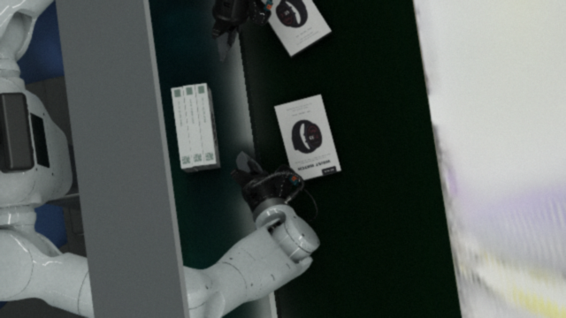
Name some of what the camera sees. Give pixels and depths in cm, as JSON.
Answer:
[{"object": "white watch box", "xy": [302, 146], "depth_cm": 220.2}]

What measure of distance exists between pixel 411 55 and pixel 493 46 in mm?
491

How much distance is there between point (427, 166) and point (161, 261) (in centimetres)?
131.7

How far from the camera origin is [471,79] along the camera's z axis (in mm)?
1747

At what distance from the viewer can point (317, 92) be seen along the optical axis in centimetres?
223.5

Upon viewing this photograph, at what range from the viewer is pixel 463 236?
1725 mm

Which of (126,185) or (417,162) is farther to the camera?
(417,162)

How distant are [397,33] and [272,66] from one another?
0.27m

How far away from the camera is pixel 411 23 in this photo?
2242mm

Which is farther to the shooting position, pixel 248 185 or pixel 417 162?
pixel 417 162

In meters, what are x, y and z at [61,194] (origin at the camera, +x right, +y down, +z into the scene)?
(-0.429, 0.069, 2.093)

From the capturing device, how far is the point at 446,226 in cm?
220.1

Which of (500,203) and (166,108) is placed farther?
(166,108)

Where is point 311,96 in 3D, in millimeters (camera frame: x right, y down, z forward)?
(59, -128, 2211)

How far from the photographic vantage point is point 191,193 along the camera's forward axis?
2220mm

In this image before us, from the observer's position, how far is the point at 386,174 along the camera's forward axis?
2215 millimetres

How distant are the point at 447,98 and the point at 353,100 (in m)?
0.50

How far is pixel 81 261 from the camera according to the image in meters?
1.76
